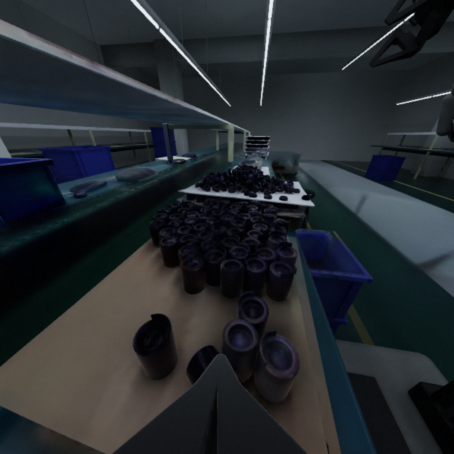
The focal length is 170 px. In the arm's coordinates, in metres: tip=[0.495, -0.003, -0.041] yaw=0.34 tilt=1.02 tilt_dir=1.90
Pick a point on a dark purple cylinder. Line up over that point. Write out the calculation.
Dark purple cylinder: at (258, 267)
Going straight down, the gripper lands at: (221, 405)
Gap right in the image ≈ 0.046 m
Gap up in the image ≈ 0.129 m
Image right, in the arm's axes = (cos(yaw), sin(yaw)) = (cos(0.34), sin(0.34)) = (0.943, 0.333)
Image up, in the arm's axes = (-sin(yaw), cos(yaw)) = (-0.333, 0.943)
Move = gap right × image right + gap up × image up = 0.046 × (0.943, 0.333) + 0.129 × (-0.333, 0.943) = (0.000, 0.137) m
Goal = tip + move = (0.495, -0.003) + (0.000, 0.137) = (0.495, 0.134) m
Distance to move = √(0.000² + 0.137²) = 0.137 m
Already lined up (within 0.02 m)? 0.137 ≥ 0.02, so no
